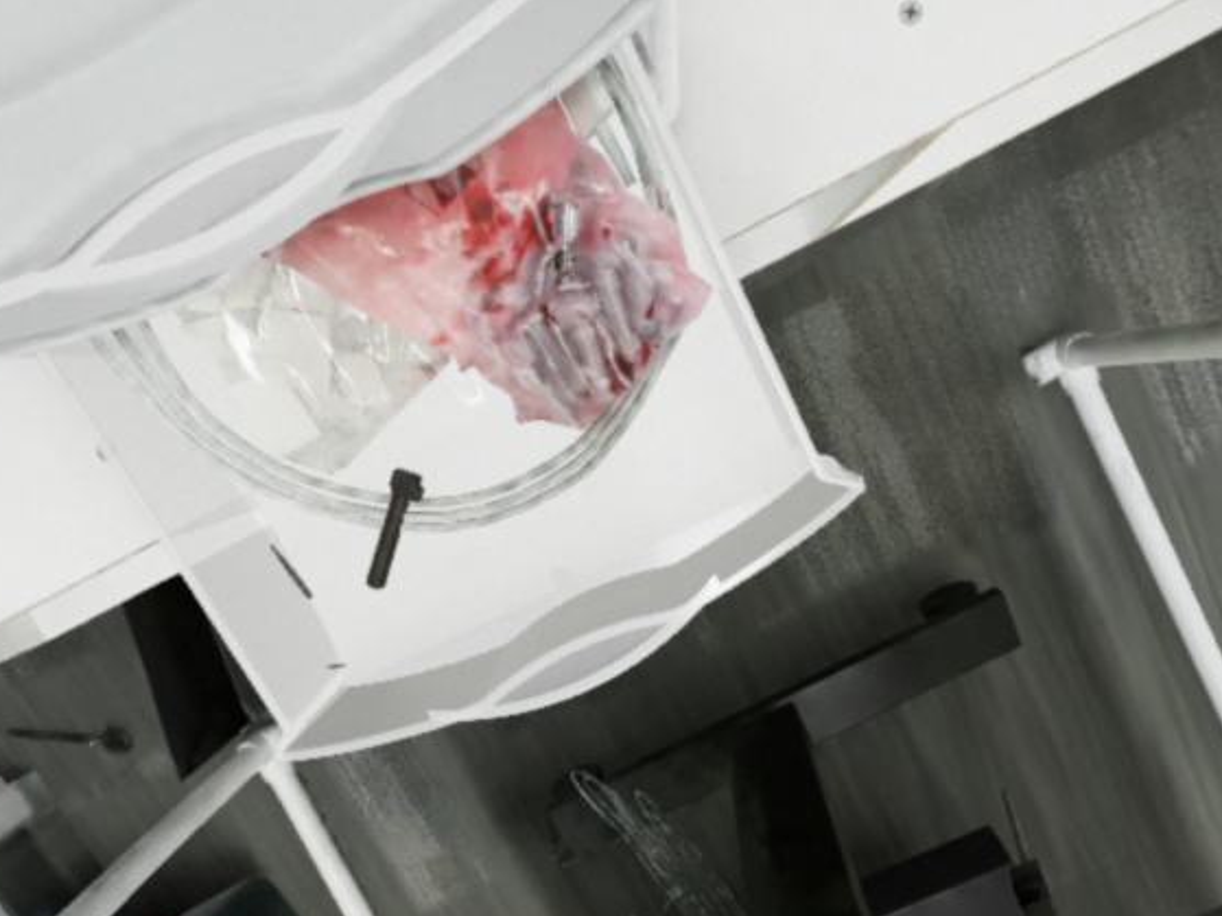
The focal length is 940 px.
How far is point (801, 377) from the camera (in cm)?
113.7
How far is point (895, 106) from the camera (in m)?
0.29
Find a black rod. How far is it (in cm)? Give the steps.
Position in the image: (405, 492)
Opposite edges: (382, 587), (410, 470)
Size in pixels = sqrt((410 - 382)**2 + (587 - 470)**2) = 120 px
Actual size ~ 3.5 cm
Distance = focal length * actual size / size in pixels = 940 * 3.5 / 120 = 27.4 cm
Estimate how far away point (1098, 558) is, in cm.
118.3
